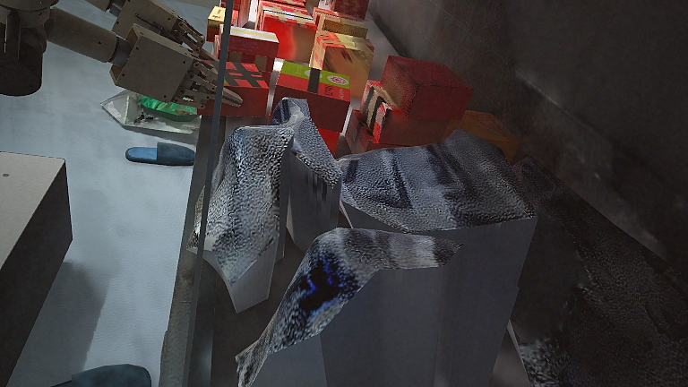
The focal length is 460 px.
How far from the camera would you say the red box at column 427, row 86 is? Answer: approximately 0.695 m
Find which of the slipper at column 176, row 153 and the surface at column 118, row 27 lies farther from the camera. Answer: the slipper at column 176, row 153
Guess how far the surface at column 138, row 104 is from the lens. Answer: approximately 1.876 m
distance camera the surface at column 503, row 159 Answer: approximately 0.555 m
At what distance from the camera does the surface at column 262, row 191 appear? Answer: approximately 0.498 m
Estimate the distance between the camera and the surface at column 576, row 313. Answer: approximately 0.468 m
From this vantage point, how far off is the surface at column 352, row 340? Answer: approximately 0.320 m
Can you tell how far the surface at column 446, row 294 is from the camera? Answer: approximately 0.350 m
